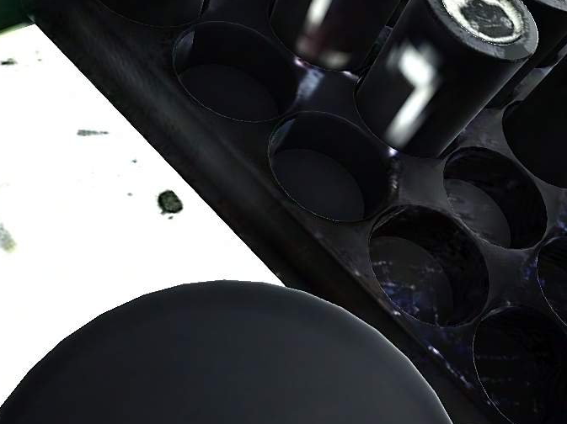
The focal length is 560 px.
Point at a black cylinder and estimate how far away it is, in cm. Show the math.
Position in the image: (491, 41)
Edges: (397, 21), (486, 103)
Size in the image = √((486 − 397)² + (103 − 21)²) = 121 px
Physical size ≈ 5.7 cm
Depth = focal length × physical size ÷ size in the image = 560 × 5.7 ÷ 121 = 26.4 cm
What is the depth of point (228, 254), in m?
0.272
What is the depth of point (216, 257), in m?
0.269
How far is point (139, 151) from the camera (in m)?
0.280
